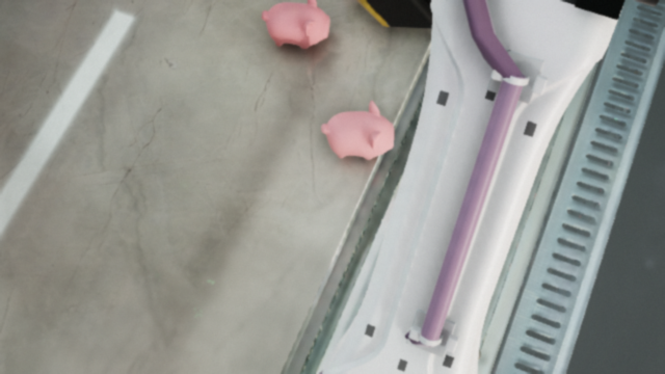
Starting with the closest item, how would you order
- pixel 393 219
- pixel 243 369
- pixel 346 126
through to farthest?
pixel 393 219 < pixel 243 369 < pixel 346 126

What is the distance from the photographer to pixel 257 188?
2.106 feet

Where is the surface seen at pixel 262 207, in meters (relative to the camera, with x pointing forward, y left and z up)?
(0.636, 0.046, -0.013)

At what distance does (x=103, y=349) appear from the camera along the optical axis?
23.33 inches

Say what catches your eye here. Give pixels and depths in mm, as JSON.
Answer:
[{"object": "pink plastic toy", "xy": [356, 141], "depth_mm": 632}]

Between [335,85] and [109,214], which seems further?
[335,85]

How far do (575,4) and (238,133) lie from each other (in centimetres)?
37.3

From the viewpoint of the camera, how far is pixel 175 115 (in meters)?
0.667

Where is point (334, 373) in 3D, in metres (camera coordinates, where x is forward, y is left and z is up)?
(0.399, -0.001, -0.077)

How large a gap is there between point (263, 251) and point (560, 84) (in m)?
0.323

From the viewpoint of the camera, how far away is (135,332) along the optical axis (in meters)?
0.597

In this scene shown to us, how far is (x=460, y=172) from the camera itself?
0.352 m

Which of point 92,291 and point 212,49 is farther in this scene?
point 212,49

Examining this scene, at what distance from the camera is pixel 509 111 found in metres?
0.332

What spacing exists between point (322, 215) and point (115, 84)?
0.179 metres

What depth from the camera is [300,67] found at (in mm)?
685

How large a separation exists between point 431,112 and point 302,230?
0.289m

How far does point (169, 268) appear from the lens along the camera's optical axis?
616 mm
